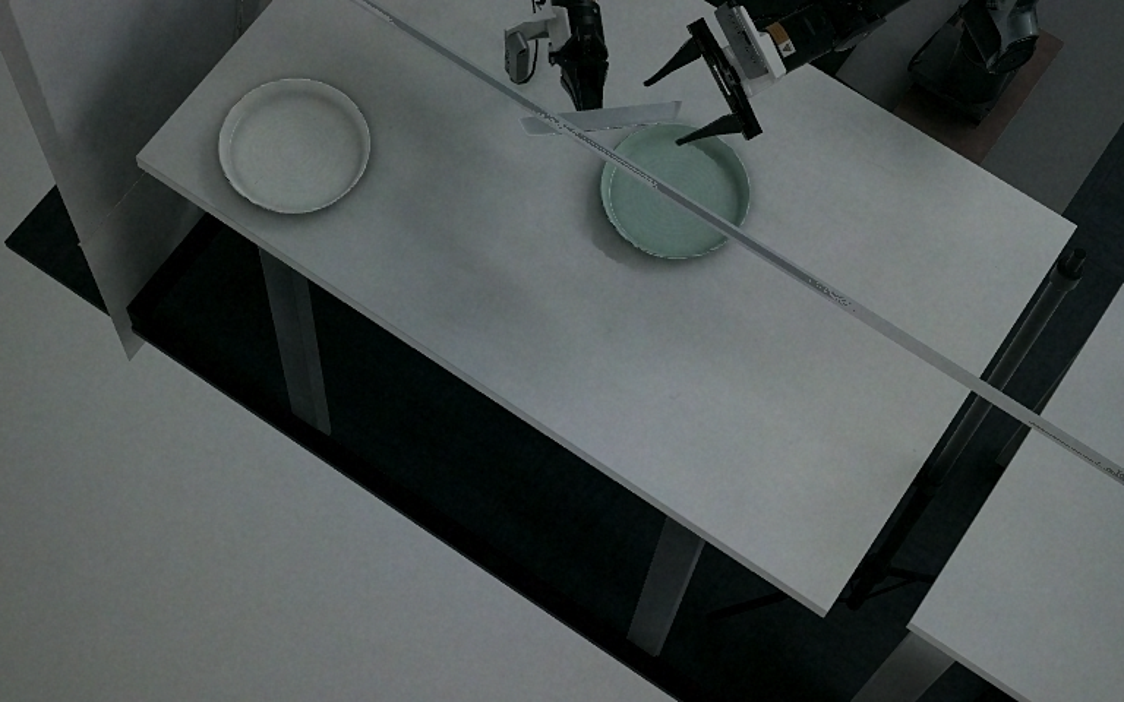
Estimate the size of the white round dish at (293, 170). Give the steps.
Real size ≈ 18.5 cm
Edges: (218, 146), (370, 146)
Size in the image = 370 - 218 = 152 px
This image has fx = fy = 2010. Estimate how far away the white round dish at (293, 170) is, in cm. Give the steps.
Distance = focal length · real size / size in the image = 2010 · 18.5 / 152 = 244.6 cm
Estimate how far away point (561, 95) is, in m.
2.535
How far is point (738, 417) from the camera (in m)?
2.383
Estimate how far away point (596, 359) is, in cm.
240.2
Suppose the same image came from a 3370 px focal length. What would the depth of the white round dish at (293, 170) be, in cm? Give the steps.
Distance = focal length · real size / size in the image = 3370 · 18.5 / 152 = 410.2 cm
